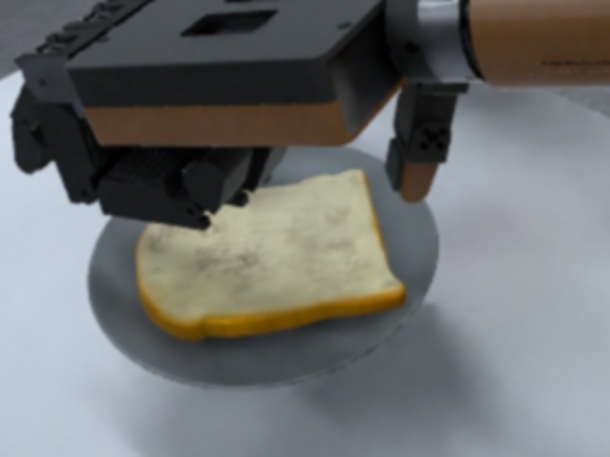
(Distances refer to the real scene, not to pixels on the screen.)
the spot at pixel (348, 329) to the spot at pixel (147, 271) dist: 12.0 cm
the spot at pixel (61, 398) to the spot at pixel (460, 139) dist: 36.4 cm
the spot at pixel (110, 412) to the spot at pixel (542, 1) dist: 43.3 cm
